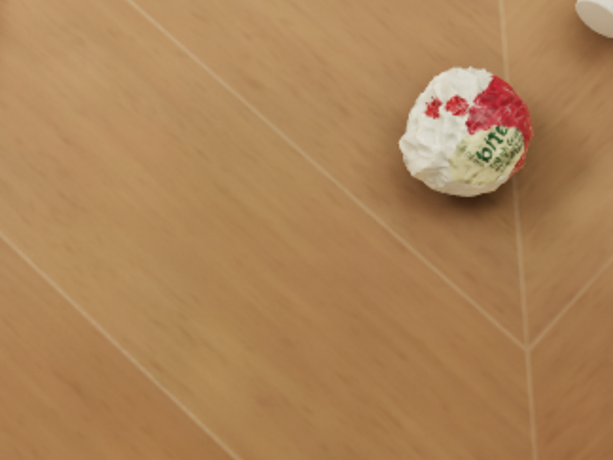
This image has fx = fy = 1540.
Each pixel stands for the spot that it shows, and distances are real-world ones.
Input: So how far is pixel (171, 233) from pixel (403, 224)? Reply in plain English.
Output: Close to 12.2 cm.
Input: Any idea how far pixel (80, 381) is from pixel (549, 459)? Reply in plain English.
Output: It comes to 24.0 cm.
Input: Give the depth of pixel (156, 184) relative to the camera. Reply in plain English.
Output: Estimated at 81.6 cm.
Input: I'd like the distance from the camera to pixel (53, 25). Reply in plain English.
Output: About 84.1 cm from the camera.
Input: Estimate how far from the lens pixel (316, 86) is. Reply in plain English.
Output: 83.3 cm, roughly.
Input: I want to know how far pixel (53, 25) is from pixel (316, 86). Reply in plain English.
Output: Close to 14.8 cm.
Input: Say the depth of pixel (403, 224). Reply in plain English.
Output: About 81.2 cm.
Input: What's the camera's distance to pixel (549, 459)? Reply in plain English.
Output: That's 77.8 cm.
